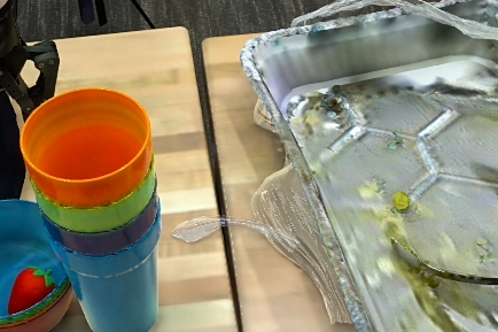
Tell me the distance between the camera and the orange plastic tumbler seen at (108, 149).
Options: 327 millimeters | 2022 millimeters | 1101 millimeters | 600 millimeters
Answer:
600 millimeters
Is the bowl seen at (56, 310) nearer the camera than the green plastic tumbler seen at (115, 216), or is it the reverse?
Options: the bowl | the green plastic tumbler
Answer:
the green plastic tumbler
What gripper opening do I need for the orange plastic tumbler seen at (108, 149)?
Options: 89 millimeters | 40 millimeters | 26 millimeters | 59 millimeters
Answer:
89 millimeters
